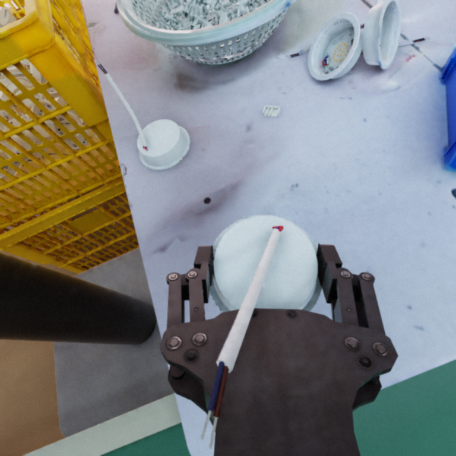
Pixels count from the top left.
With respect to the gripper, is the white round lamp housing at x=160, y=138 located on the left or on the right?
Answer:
Left, as far as I can tell.
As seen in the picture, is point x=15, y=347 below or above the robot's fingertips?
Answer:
Point x=15, y=347 appears below the robot's fingertips in the picture.
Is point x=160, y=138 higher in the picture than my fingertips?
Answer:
Yep.
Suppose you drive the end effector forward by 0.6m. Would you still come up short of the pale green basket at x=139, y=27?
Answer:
nope
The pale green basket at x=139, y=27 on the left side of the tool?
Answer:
yep
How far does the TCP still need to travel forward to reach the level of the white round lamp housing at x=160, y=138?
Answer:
0.230m or so.
